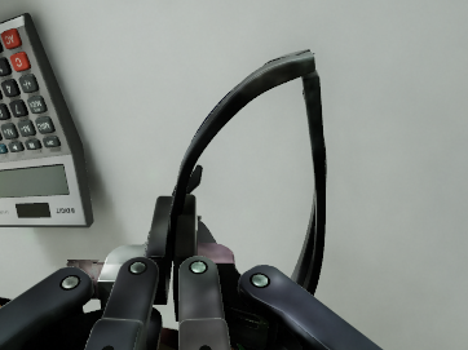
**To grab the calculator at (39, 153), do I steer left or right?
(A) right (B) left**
B

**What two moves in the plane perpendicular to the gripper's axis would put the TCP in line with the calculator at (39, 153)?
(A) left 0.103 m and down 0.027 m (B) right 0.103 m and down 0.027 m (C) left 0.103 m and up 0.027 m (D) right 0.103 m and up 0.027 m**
A

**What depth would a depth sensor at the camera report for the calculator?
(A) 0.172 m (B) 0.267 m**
B

